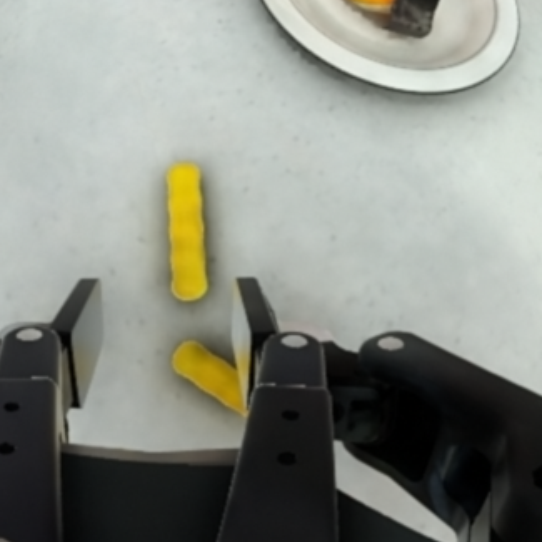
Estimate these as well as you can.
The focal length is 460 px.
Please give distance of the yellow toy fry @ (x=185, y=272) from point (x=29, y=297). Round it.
3 in

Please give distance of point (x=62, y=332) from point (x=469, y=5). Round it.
10 in

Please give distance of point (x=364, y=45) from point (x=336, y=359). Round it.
7 in

